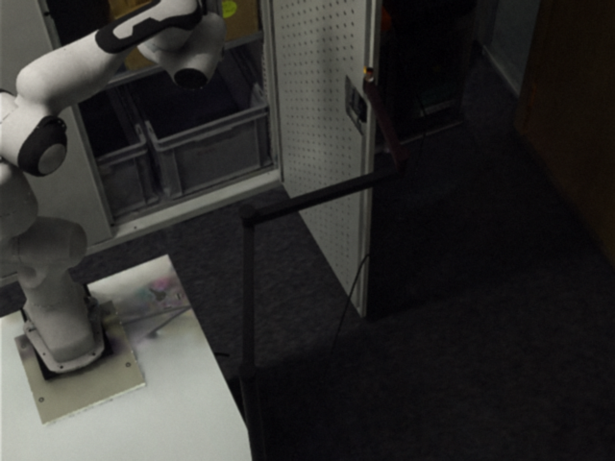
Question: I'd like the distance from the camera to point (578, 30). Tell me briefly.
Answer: The camera is 10.5 feet from point (578, 30).

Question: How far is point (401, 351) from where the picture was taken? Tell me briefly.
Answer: About 10.9 feet.

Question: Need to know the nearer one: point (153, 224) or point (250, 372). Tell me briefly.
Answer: Point (250, 372) is closest.

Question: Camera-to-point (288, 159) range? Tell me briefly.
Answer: About 11.3 feet from the camera.

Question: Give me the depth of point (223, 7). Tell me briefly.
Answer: It's roughly 9.8 feet from the lens.

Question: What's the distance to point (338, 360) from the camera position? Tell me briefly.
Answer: It's about 10.9 feet away.

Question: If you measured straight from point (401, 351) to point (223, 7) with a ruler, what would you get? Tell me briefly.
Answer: About 4.0 feet, straight-line.

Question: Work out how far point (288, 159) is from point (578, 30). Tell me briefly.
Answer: Approximately 3.3 feet.

